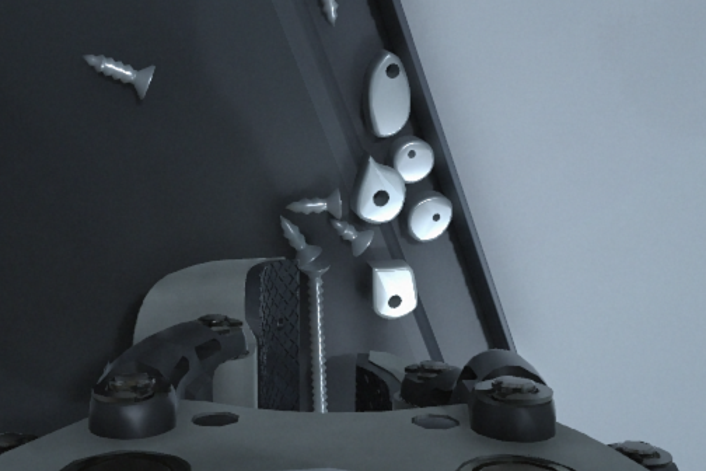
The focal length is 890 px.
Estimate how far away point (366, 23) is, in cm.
17.4
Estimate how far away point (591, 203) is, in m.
0.210
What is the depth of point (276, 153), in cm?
17.4
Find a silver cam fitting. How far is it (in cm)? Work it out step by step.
Pixel: (380, 97)
Edges: (385, 50), (385, 137)
Apparent size = 137 - 50 = 87 px
True size ≈ 1.7 cm
Depth = focal length · true size / apparent size = 890 · 1.7 / 87 = 17.4 cm
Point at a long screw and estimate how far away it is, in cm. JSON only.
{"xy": [311, 271], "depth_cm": 17.9}
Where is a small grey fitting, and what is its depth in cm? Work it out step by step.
Pixel: (401, 289)
Edges: (390, 260), (393, 318)
Apparent size = √((393 - 390)² + (318 - 260)²) = 58 px
True size ≈ 1.2 cm
Depth = focal length · true size / apparent size = 890 · 1.2 / 58 = 18.4 cm
